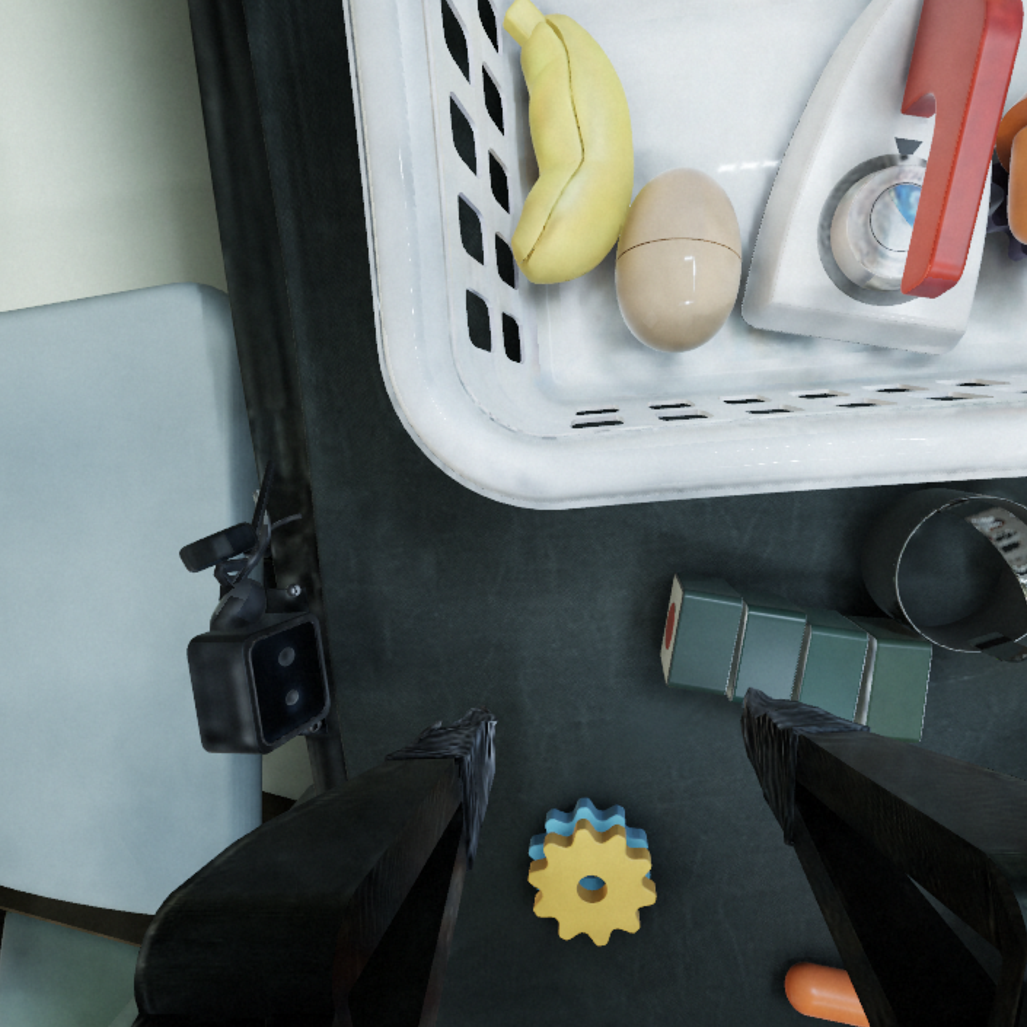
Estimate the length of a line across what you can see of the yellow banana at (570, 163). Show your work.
True size ≈ 8.4 cm
Edge pixels: (565, 14), (575, 278)
Apparent size = √((575 − 565)² + (278 − 14)²) = 264 px
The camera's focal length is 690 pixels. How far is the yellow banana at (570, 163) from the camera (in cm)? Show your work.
Depth = focal length × true size ÷ apparent size = 690 × 8.4 ÷ 264 = 22.0 cm
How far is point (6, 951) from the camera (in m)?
0.835
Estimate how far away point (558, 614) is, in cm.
28.9
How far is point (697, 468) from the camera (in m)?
0.163
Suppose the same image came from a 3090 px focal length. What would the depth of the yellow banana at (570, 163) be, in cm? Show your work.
Depth = focal length × true size ÷ apparent size = 3090 × 8.4 ÷ 264 = 98.3 cm
